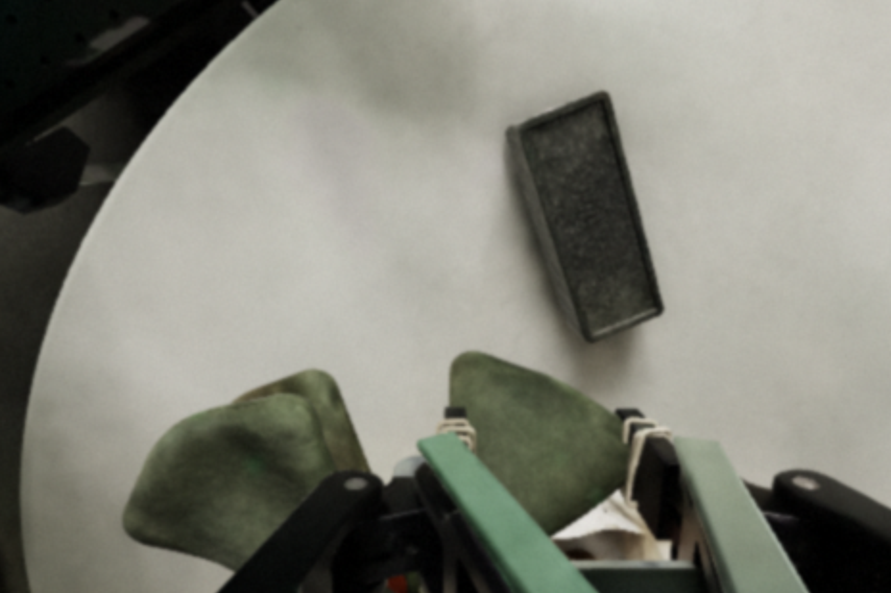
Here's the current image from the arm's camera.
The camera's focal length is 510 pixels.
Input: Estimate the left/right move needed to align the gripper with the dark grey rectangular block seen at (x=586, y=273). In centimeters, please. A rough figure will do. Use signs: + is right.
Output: 5
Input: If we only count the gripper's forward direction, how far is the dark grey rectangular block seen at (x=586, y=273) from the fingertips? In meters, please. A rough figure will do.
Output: 0.12
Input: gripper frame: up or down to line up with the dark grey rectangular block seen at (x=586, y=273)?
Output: up
